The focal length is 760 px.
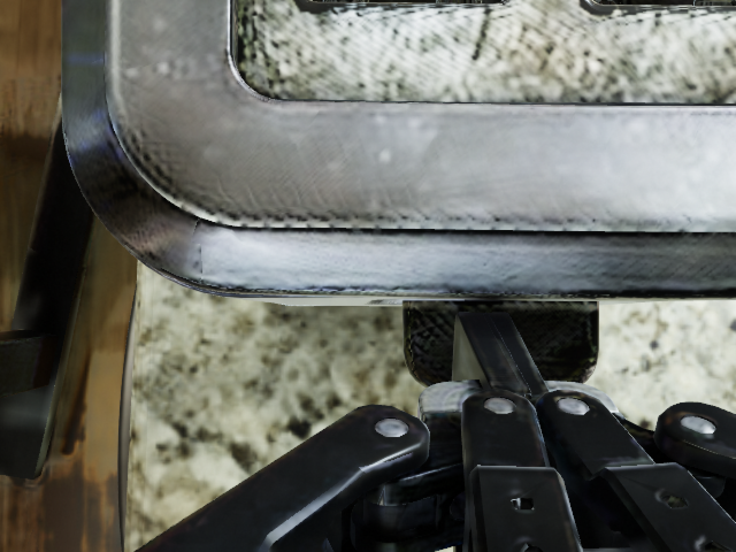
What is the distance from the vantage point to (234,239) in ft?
0.441

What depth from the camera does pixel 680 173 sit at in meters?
0.135

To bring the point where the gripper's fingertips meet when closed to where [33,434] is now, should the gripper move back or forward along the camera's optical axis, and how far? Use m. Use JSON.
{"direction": "forward", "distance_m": 0.962}

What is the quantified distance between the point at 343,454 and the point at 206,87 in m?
0.069

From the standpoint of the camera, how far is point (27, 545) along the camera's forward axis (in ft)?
3.964

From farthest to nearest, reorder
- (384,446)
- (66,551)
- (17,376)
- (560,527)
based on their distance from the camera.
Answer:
(66,551) > (17,376) > (384,446) > (560,527)

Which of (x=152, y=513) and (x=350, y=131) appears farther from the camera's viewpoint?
(x=152, y=513)

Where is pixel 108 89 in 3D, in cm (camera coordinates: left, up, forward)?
(4.5, 3.3, 13.3)

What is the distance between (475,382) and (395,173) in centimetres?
4.1

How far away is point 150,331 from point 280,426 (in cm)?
6.9

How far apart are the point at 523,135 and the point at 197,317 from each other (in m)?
0.222

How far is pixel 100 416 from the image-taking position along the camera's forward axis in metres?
1.221

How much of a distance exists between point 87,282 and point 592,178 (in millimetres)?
1203

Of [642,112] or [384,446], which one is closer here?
[384,446]

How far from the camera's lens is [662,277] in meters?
0.141

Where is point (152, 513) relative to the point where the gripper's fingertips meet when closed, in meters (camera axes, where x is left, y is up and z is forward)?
(0.116, -0.084, 0.154)

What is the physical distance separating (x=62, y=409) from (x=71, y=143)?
1189 mm

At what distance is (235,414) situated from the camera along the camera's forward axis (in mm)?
327

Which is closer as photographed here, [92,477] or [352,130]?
[352,130]

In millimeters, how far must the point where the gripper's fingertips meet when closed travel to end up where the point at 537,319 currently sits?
27

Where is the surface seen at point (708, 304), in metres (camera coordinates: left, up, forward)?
(-0.149, -0.012, 0.334)

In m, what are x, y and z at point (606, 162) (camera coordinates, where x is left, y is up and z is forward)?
(-0.042, 0.020, 0.136)

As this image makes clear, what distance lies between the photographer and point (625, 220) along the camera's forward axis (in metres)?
0.134

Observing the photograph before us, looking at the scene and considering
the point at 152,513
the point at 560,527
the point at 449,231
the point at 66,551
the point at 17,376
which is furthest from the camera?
the point at 66,551

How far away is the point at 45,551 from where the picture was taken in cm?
120.8

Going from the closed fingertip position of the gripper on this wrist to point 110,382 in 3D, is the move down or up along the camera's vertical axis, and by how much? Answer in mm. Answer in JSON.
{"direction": "down", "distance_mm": 154}

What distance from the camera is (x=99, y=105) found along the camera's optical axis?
0.440ft
